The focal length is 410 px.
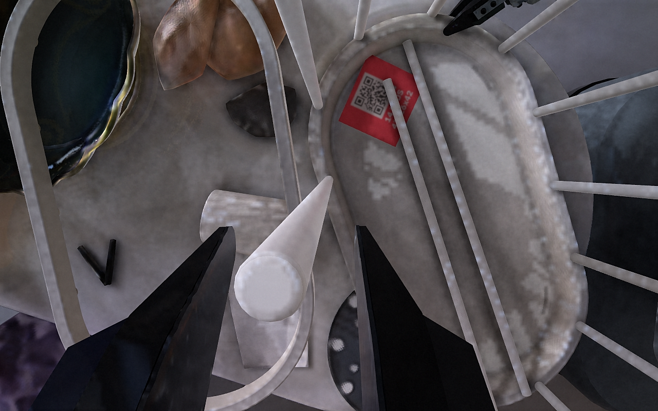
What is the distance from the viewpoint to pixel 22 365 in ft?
1.456

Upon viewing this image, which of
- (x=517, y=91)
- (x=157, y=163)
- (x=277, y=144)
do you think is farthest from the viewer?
(x=157, y=163)

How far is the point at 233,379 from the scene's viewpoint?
491 millimetres

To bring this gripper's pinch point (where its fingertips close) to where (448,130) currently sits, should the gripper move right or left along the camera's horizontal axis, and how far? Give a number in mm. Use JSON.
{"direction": "right", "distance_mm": 140}

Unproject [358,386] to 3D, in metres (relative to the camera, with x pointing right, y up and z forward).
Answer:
(0.035, -0.216, 0.489)

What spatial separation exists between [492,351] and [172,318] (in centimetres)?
50.2

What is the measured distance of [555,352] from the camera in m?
0.458

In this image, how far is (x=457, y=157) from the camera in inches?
18.13

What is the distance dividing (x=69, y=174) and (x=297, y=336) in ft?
0.879

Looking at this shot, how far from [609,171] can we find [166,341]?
2.338 ft

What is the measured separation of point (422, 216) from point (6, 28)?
1.423 ft

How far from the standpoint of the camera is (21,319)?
504 mm

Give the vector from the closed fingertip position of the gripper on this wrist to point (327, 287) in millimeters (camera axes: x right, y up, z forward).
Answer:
(5, -90, 398)

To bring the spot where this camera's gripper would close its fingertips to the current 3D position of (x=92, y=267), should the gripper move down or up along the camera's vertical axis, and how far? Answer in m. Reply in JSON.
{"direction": "down", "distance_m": 0.065}

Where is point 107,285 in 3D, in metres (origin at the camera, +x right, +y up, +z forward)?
(-0.258, -0.093, 0.480)

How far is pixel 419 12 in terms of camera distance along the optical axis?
0.449 meters

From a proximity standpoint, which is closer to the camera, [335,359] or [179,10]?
[179,10]

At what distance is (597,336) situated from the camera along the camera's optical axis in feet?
1.364

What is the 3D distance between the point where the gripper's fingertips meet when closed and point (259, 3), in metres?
0.379

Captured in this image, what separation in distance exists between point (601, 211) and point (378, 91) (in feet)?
1.362

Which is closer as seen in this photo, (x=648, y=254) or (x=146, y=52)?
(x=146, y=52)

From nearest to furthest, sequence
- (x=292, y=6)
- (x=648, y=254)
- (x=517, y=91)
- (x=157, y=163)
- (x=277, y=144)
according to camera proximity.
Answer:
(x=292, y=6) → (x=277, y=144) → (x=517, y=91) → (x=157, y=163) → (x=648, y=254)

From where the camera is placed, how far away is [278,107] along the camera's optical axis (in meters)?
0.366

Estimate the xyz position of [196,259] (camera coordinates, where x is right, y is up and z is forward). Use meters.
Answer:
(-0.022, -0.009, 0.067)

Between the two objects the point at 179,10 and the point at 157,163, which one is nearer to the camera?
the point at 179,10

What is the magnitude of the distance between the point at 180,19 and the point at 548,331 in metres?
0.513

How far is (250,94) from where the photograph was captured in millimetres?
444
